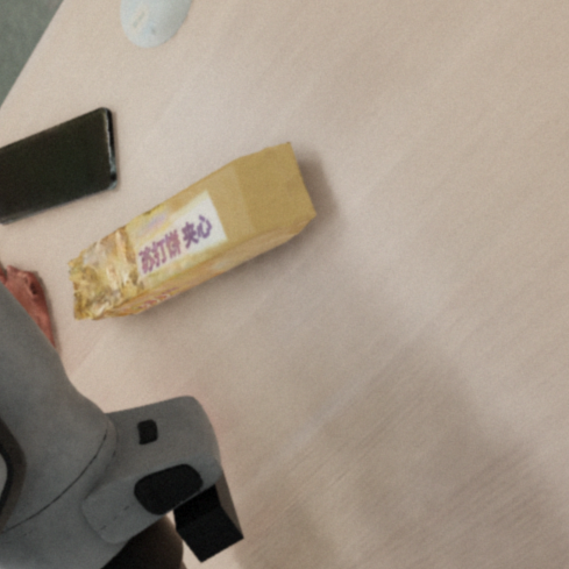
Along the viewing direction, how far away is point (130, 258)? Reply in plain English.
Somewhere near 474 millimetres.
For the pale blue disc located at (157, 22) and the golden snack package located at (253, 207), whose distance to the camera is larger? Reply in plain English.
I'd go with the pale blue disc.
i need the depth for point (29, 517)
Reply in plain English.
The depth is 269 millimetres.
How much distance separates the camera from the black smartphone located at (66, 169)? Reply in plain English.
Looks like 568 millimetres.
Estimate the distance from the camera to point (66, 524). Reply in plain English.
277 millimetres, roughly.
Note to self: check how much farther point (85, 166) is from the camera than point (90, 450). Reply in plain English.
268 millimetres more distance.
If you measured straight from the black smartphone located at (66, 169) to the pale blue disc located at (157, 22) with a ruler, what would you get? Reply in plain English.
Around 152 millimetres, point to point.
Range to point (263, 215)? Reply in plain English.
424 millimetres from the camera.
